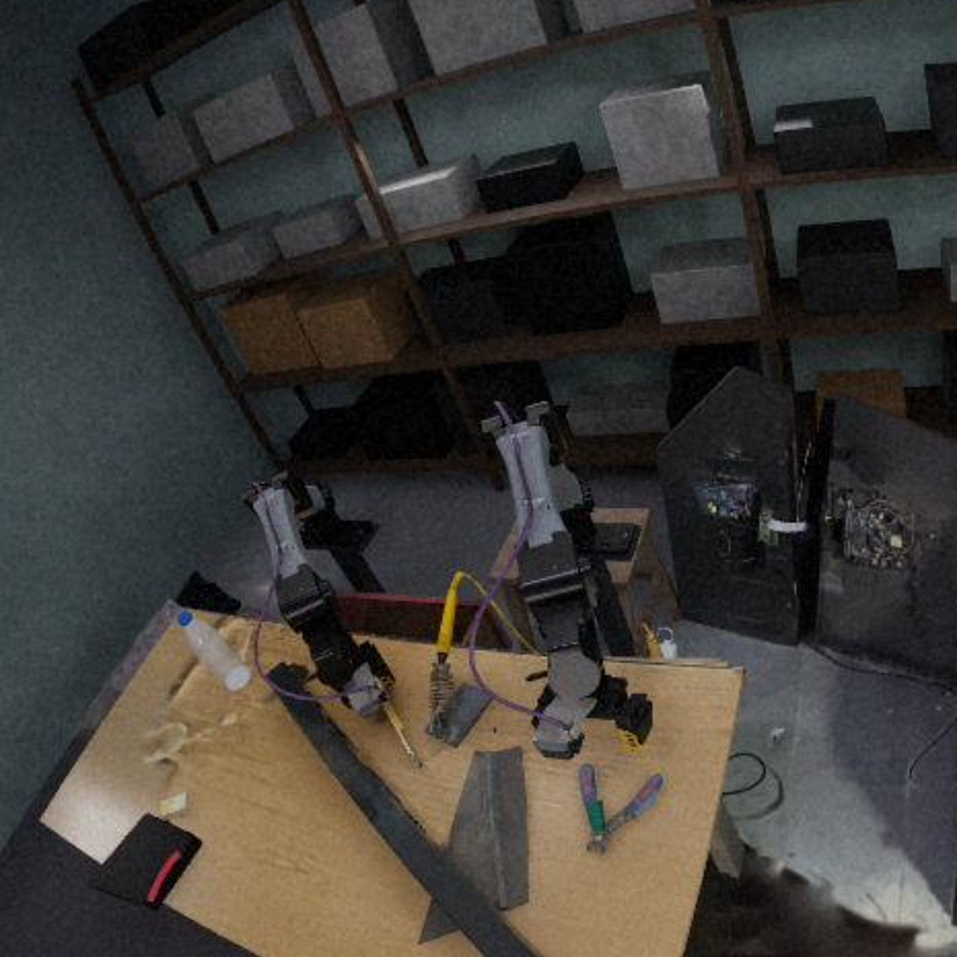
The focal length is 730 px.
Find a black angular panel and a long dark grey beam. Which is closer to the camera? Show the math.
Black angular panel: at (739, 575), depth ≈ 195.8 cm
Long dark grey beam: at (501, 937), depth ≈ 75.6 cm
Depths: 75.6 < 195.8
Closer to the camera: long dark grey beam
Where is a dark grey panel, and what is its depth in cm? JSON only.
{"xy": [923, 573], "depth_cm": 168.1}
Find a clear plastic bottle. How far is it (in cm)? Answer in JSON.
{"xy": [233, 667], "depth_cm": 129.4}
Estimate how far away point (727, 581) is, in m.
1.982
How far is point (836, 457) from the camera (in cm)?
176.5
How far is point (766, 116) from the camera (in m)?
2.027
